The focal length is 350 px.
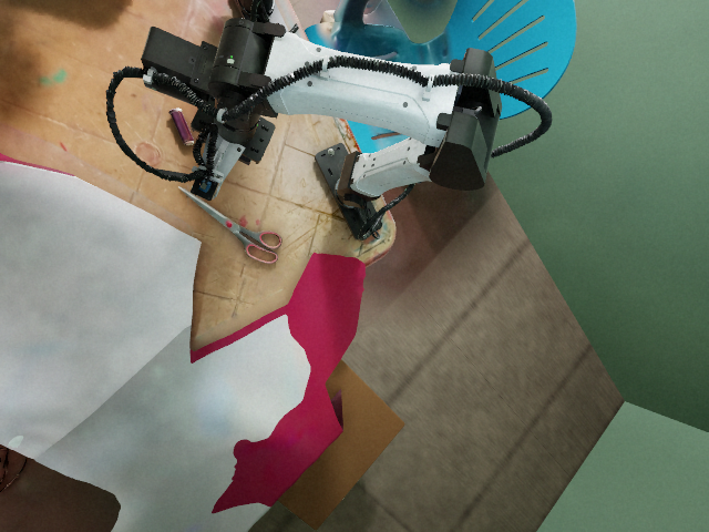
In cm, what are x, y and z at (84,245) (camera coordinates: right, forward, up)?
(-44.3, 57.4, 3.4)

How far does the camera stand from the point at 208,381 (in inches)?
25.27

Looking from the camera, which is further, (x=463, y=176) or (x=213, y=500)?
(x=213, y=500)

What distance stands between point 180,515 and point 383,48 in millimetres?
1290

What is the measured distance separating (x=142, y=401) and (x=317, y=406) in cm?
31.2

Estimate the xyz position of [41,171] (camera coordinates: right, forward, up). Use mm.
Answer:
(-472, 527, 143)

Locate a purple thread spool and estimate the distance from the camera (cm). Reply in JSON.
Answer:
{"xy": [188, 139], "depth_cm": 63.8}

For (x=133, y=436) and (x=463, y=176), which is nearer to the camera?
(x=463, y=176)

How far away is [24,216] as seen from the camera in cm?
52.9

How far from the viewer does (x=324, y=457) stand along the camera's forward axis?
3.345 feet

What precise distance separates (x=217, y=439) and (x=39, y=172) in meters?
0.506

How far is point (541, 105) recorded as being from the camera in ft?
1.065

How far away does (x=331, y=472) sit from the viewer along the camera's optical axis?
1.029 m

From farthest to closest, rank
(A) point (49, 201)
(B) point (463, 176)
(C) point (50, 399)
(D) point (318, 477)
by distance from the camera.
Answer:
(D) point (318, 477) > (C) point (50, 399) > (A) point (49, 201) > (B) point (463, 176)

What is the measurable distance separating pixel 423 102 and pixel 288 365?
0.519 m

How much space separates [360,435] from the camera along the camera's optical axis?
1.055 meters

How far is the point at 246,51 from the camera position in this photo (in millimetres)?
333

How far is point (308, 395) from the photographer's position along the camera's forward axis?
2.189 ft
